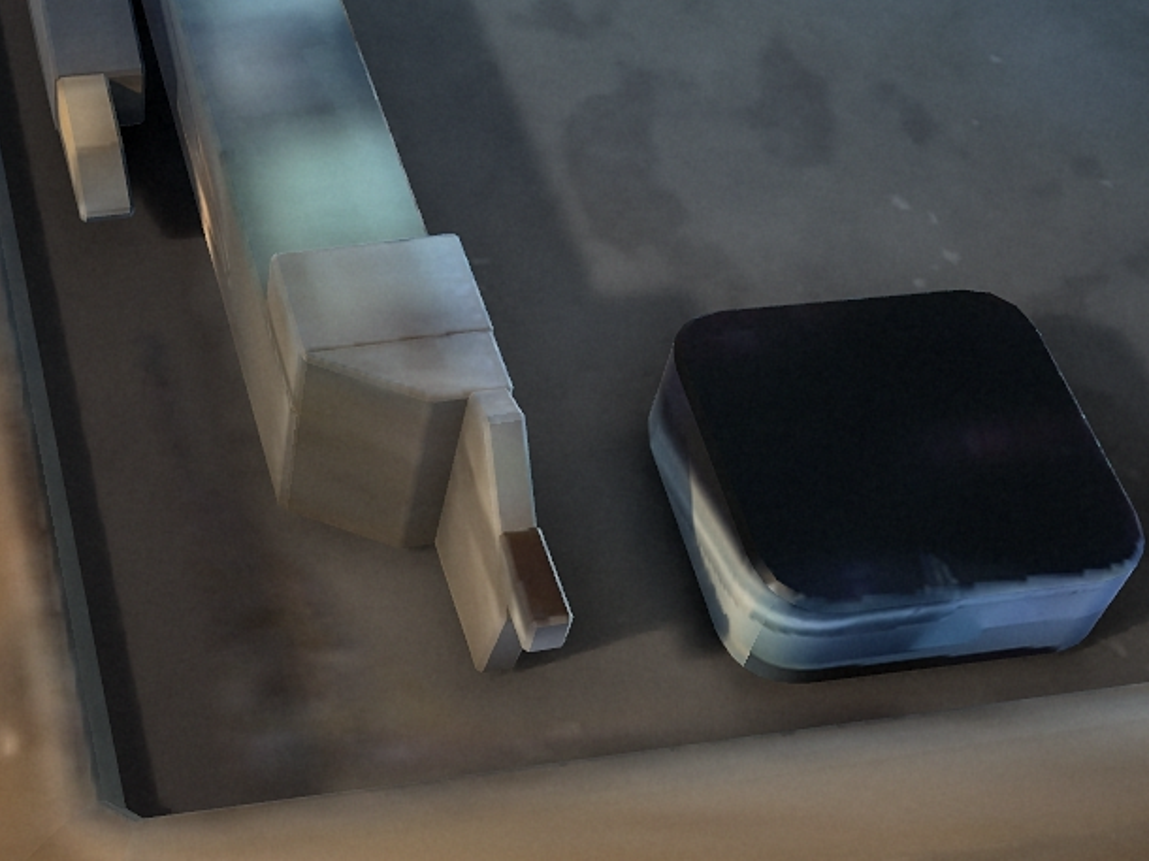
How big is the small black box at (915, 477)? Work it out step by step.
Actual span ≈ 5.3 cm
Edge pixels: (672, 508), (1105, 454)
Span in the image = √((1105 - 672)² + (508 - 454)²) = 436 px
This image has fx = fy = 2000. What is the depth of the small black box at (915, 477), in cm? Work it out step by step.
Distance = focal length · actual span / span in the image = 2000 · 5.3 / 436 = 24.3 cm
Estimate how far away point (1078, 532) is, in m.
0.236
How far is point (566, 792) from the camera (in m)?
0.223
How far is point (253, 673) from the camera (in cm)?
23.7
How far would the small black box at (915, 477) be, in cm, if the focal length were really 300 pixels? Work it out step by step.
Distance = focal length · actual span / span in the image = 300 · 5.3 / 436 = 3.6 cm
